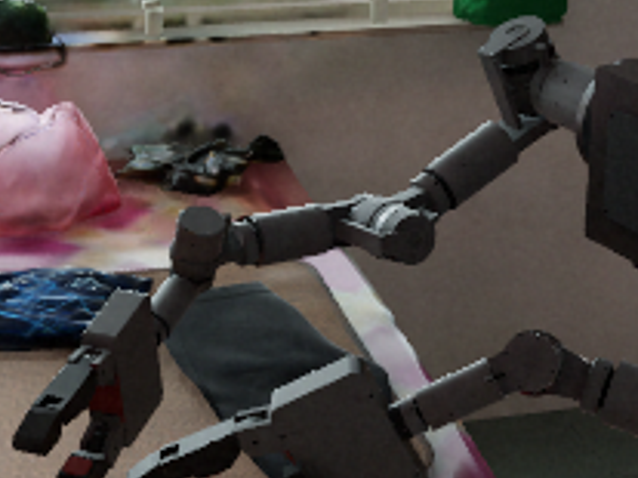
The blue patterned garment at <26, 294> sits 9.6 ft from the camera.
The dark green pouch at <16, 16> sits 11.4 ft from the camera.
Point <195, 239> sits 8.3 ft from the camera.
Point <177, 174> sits 11.4 ft from the camera.
Point <164, 467> sits 6.8 ft from the camera.
